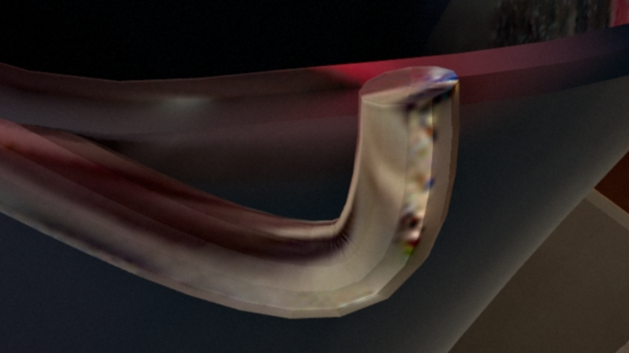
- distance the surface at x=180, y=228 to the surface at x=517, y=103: 2 in
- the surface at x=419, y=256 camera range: 21 in
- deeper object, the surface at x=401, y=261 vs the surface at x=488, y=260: The surface at x=488, y=260
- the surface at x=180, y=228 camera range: 21 in
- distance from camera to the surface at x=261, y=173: 22 in
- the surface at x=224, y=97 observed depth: 21 in
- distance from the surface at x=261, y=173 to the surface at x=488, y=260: 3 in
